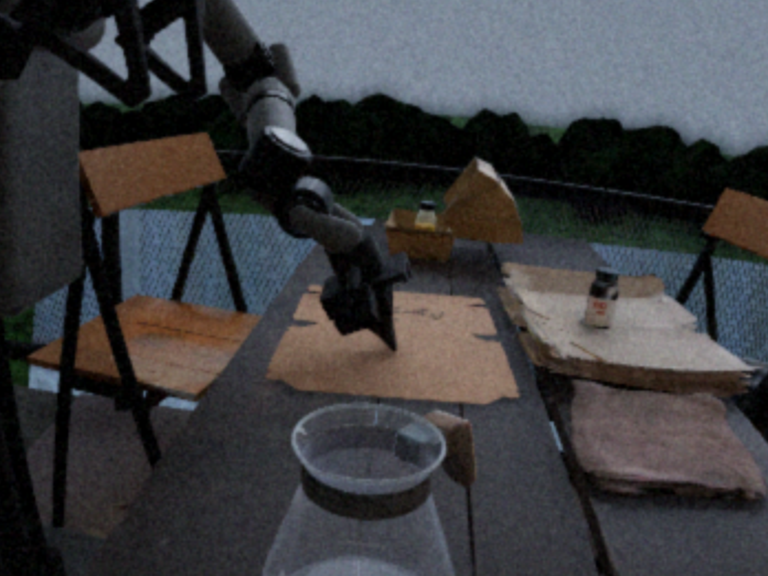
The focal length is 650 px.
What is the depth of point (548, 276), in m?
1.011
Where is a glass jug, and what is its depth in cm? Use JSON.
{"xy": [325, 568], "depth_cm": 32.3}
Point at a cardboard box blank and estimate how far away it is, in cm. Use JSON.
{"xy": [451, 371], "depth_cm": 73.3}
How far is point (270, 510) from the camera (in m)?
0.471
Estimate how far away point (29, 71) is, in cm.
56.3
